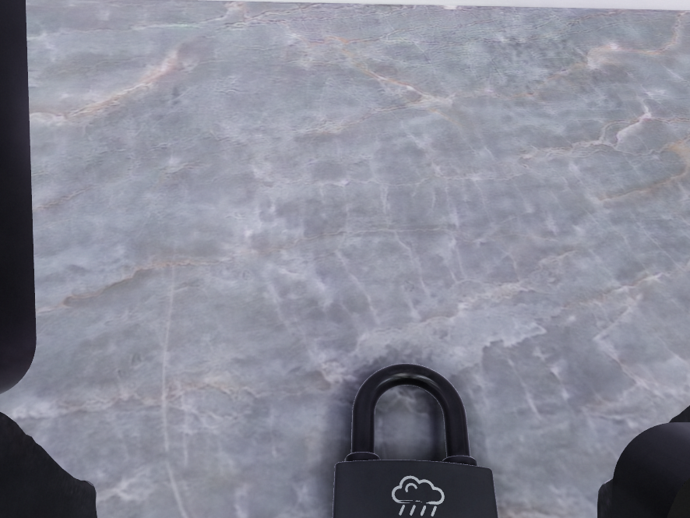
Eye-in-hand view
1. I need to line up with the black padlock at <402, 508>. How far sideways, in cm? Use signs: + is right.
+1.6
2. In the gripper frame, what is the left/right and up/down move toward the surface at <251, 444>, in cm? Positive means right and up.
-3.7, -3.2
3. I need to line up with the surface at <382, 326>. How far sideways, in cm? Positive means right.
+1.4
